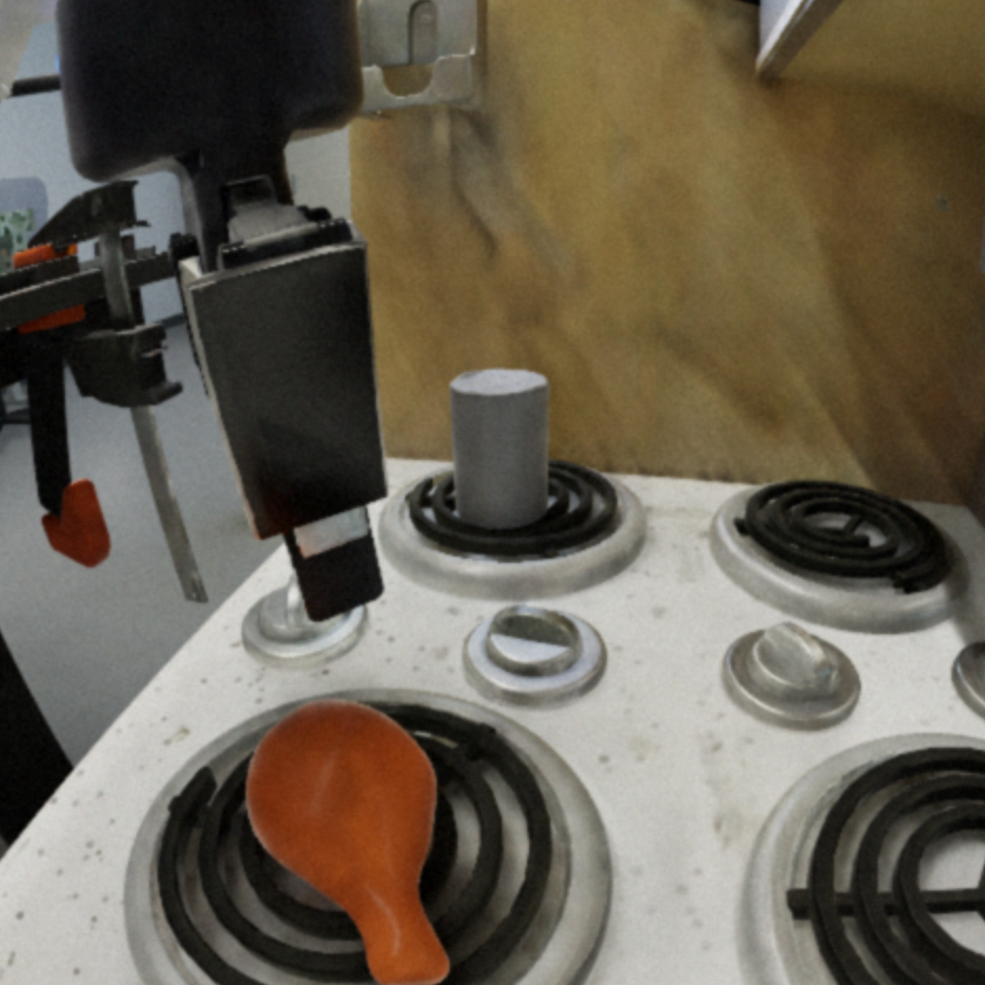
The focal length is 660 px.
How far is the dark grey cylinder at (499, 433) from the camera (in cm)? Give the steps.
True span ≈ 7.1 cm
Endpoints: (499, 370), (499, 529)
Apparent span = 529 − 370 = 159 px
Distance from the camera = focal length × true span ÷ apparent span = 660 × 7.1 ÷ 159 = 29.5 cm
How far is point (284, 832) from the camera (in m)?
0.124
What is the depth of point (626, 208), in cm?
32.2
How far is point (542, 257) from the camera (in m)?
0.342
